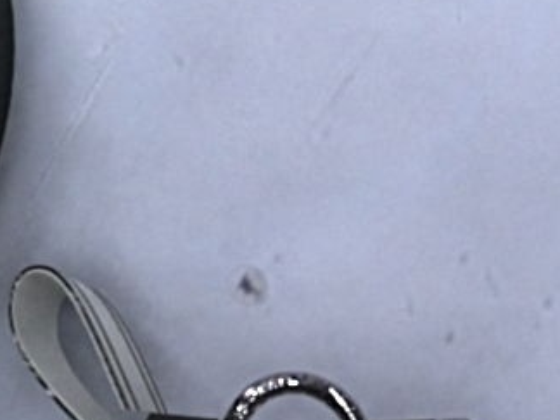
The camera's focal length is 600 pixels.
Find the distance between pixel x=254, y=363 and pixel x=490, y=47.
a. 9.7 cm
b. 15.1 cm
a
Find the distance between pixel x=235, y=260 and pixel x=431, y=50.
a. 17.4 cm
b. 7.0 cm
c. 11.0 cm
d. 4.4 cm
b
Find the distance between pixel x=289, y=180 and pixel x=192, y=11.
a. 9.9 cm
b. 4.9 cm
b
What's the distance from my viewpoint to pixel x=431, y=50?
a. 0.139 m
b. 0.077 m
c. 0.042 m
a
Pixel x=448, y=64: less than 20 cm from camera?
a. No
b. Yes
b
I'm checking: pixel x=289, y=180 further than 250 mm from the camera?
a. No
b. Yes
a
